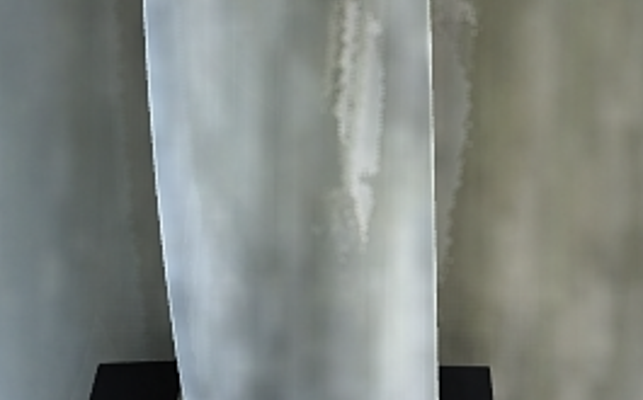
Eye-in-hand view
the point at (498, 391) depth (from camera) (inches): 5.0
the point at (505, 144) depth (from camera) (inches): 4.8
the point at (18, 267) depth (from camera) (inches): 5.1
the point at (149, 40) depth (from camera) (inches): 3.1
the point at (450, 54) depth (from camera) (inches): 4.7
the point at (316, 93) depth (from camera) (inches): 3.0
